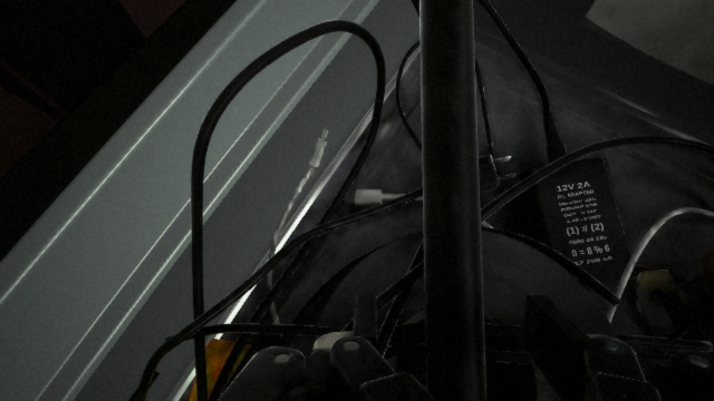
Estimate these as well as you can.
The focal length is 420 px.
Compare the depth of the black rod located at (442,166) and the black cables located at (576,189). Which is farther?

The black cables.

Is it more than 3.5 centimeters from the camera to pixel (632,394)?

Yes.

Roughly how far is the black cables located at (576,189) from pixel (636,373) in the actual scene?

Around 19.1 centimeters.

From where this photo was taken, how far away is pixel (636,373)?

Around 10.1 centimeters.

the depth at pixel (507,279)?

Around 21.1 centimeters.

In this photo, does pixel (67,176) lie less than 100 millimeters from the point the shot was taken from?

No.

